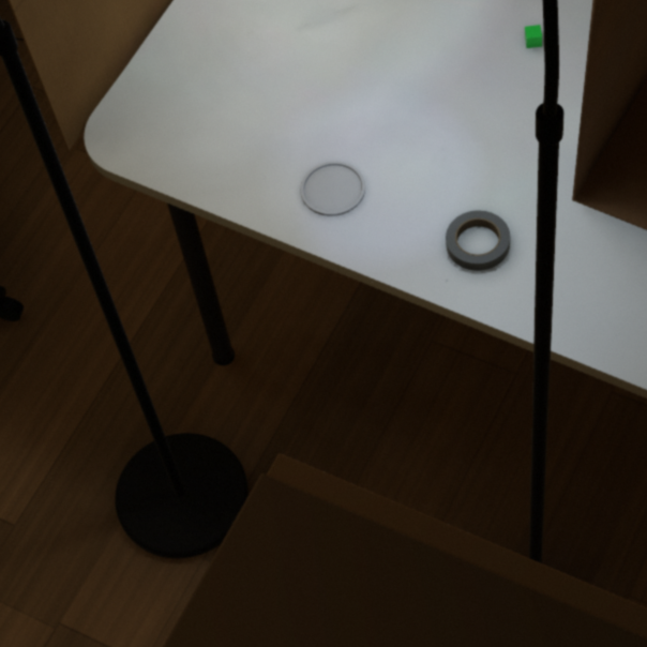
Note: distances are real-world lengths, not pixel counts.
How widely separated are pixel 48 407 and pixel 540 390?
139.8 centimetres

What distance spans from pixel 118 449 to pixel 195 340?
0.897 ft

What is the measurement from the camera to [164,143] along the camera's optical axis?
263.5cm

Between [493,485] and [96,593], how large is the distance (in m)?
0.75

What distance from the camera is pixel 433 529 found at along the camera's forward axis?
1108mm

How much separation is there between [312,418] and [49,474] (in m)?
0.51

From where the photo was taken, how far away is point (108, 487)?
3161 mm

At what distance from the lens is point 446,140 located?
8.478ft

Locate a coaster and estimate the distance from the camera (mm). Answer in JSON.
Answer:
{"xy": [333, 190], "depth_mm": 2553}

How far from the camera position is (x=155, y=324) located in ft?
10.96

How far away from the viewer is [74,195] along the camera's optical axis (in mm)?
3524

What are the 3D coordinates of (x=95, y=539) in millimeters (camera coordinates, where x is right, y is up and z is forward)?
(-423, -401, 3109)

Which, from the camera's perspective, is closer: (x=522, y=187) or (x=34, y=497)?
(x=522, y=187)

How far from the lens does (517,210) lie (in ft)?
8.22

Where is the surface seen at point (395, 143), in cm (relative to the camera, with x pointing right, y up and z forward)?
(11.2, 28.0, 259.1)

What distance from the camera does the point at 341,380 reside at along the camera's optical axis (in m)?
3.23

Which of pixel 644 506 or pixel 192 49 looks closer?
pixel 192 49

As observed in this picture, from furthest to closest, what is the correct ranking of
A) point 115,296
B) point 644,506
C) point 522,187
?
1. point 115,296
2. point 644,506
3. point 522,187
